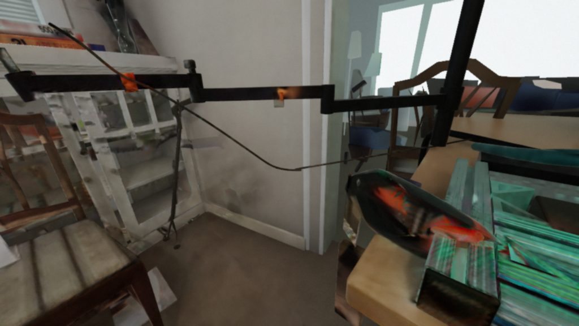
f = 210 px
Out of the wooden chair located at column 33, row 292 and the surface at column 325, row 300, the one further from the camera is the surface at column 325, row 300.
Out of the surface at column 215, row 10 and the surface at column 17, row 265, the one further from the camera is the surface at column 215, row 10.
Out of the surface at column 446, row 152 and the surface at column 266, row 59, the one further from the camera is the surface at column 266, row 59.
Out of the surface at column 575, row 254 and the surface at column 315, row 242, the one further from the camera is the surface at column 315, row 242.
